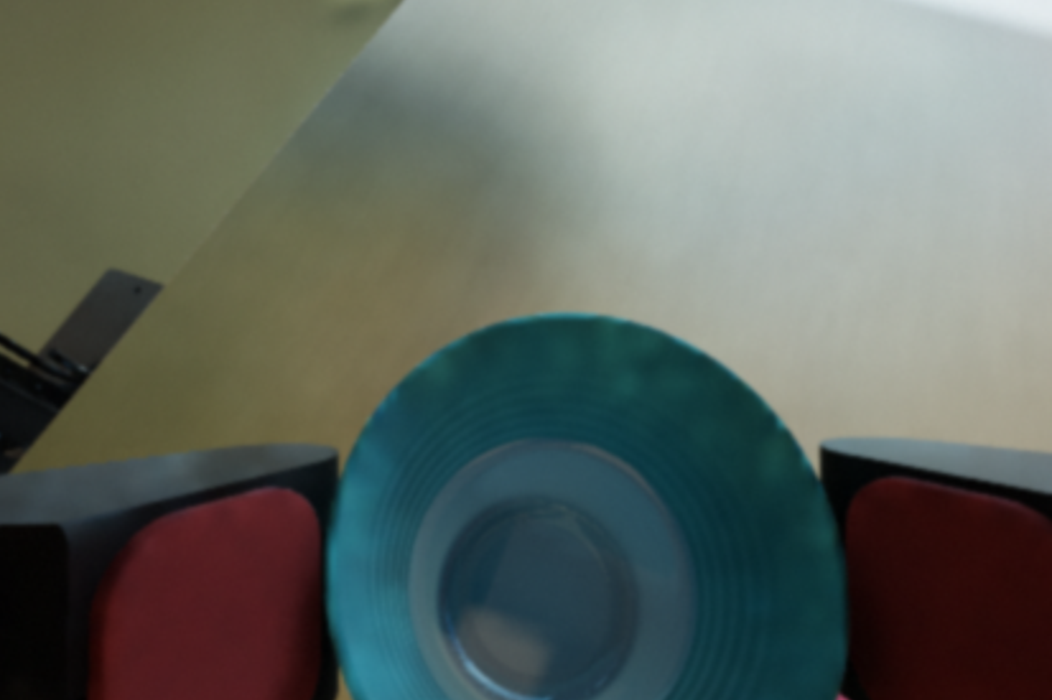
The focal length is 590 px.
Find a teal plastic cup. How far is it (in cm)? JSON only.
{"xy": [625, 479], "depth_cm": 13.5}
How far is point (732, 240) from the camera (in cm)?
41.7
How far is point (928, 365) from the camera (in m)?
0.368
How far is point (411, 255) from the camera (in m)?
0.414
